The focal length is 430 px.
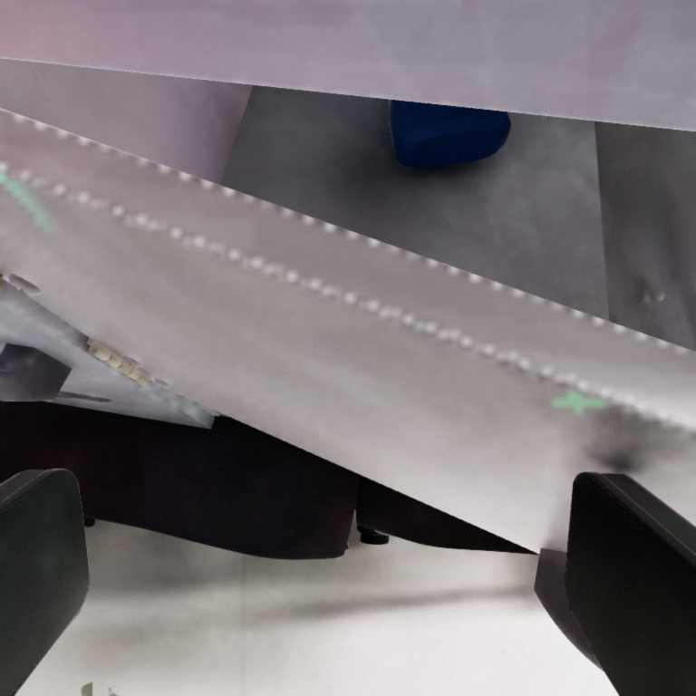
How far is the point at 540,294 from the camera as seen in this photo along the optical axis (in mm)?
240

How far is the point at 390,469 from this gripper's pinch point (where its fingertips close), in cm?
8.7

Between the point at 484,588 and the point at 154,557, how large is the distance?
0.58m

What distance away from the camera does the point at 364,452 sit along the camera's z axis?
0.14 m

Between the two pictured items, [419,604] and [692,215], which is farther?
[419,604]

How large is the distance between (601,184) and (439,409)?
272 mm

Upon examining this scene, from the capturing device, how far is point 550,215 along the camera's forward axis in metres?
0.26

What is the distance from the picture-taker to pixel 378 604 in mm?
726

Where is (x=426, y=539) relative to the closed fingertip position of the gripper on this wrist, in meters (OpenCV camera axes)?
(0.067, 0.131, 0.279)

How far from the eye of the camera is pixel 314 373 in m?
0.08

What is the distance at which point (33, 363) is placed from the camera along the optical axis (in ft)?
0.60

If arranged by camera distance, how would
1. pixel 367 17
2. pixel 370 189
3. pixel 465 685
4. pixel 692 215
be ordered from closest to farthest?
pixel 367 17 < pixel 692 215 < pixel 370 189 < pixel 465 685

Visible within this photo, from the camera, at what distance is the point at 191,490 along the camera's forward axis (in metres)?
0.36

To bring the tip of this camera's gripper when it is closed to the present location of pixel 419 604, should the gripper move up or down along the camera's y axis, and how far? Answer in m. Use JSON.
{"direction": "down", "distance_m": 0.411}

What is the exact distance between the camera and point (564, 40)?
0.04m

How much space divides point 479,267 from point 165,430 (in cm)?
29.7

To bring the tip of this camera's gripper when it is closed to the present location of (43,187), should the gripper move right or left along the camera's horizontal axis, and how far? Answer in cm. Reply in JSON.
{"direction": "left", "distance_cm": 3.5}

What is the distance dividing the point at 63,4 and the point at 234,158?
25.1 centimetres

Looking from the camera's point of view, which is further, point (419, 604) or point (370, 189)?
point (419, 604)

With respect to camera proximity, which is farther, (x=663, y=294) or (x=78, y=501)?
(x=663, y=294)

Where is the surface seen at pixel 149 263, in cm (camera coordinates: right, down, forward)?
(-2.9, -1.2, 6.2)

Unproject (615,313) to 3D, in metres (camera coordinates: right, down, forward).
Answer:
(0.144, -0.019, 0.230)

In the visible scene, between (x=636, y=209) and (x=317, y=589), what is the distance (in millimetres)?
734

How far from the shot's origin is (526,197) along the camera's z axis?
266 mm

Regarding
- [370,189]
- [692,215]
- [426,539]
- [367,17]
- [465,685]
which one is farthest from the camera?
[465,685]

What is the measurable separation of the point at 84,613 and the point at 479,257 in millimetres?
858

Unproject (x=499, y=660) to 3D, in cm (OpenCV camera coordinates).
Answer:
(24.9, 51.2, 69.9)
